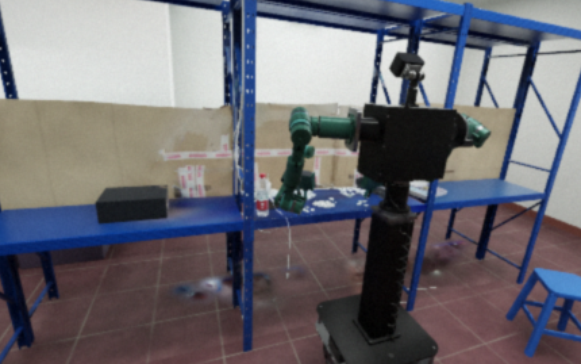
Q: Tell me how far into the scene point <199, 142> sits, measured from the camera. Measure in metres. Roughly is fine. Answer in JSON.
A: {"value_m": 1.8}
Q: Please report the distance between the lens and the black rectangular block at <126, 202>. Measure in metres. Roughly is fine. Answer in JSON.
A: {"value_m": 1.5}
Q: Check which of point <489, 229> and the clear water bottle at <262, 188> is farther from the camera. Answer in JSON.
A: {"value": "point <489, 229>"}
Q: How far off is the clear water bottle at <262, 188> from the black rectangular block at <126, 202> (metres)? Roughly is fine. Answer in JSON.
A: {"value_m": 0.6}
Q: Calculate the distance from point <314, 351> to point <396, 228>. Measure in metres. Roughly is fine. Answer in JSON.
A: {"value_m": 1.1}
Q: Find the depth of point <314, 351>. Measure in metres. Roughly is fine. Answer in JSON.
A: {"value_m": 1.8}
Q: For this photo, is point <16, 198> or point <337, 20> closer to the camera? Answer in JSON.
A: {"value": "point <16, 198>"}
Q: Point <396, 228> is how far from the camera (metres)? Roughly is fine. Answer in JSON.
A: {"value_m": 1.3}
